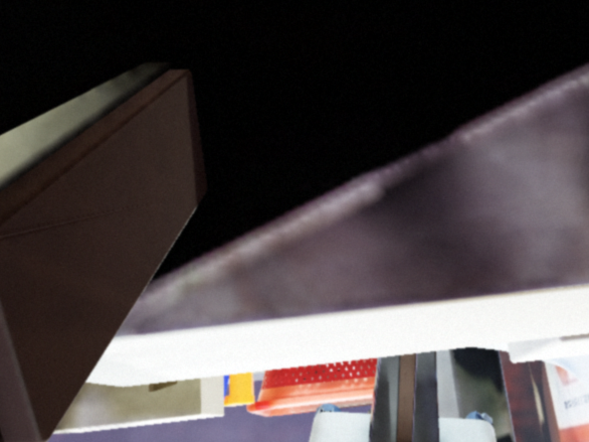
Along the approach axis only, how far from the fingertips to the spot at <497, 323> in m? No need to be exact. Use a full sentence.
=> The along-axis distance from the fingertips to the spot at <497, 323> works out to 0.01 m.
How do I reposition the tool tip sideways and up or down so it's aimed at the spot at <497, 323> in m? No need to be exact. Use a full sentence.
=> To face the spot at <497, 323> head-on, the hand should translate 0.02 m right and 0.05 m down.
